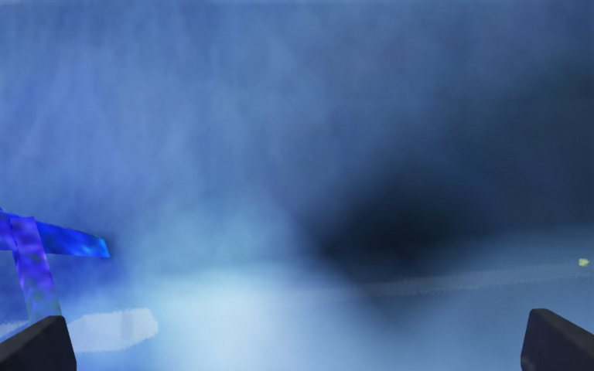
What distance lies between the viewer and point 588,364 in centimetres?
8.8

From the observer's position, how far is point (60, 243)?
65.0cm

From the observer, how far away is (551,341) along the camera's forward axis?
0.101 meters

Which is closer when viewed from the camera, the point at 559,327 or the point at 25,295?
the point at 559,327

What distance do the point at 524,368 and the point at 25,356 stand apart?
0.300 feet

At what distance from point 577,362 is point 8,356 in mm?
89

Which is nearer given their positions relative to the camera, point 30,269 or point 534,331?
point 534,331

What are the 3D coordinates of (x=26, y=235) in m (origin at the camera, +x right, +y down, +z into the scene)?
(-0.270, 0.050, 0.581)

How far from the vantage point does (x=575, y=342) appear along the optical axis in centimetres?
9.2

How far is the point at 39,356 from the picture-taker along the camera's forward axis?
0.101 metres

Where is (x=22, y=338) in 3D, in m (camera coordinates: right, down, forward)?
(-0.047, 0.026, 0.099)

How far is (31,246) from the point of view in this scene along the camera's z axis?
576mm

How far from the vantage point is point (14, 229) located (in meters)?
0.578

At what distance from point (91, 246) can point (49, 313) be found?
0.562 ft

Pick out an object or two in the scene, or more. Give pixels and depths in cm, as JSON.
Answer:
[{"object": "blue stool", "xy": [39, 290], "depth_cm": 55.3}]

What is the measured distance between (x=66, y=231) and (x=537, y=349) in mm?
650

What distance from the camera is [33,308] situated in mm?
541
